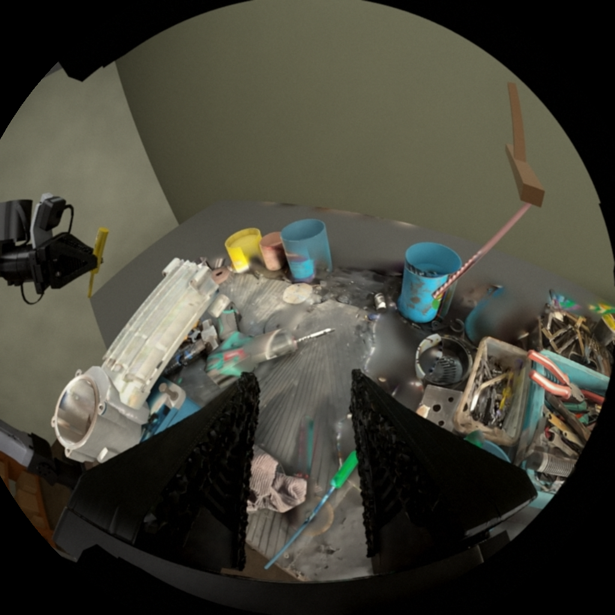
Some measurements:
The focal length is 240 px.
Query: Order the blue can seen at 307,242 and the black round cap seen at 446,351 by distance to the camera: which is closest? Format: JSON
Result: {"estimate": "black round cap"}
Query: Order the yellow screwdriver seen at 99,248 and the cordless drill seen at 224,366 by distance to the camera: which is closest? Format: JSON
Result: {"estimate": "yellow screwdriver"}
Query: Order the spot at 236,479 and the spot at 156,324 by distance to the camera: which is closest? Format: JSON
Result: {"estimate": "spot at 236,479"}
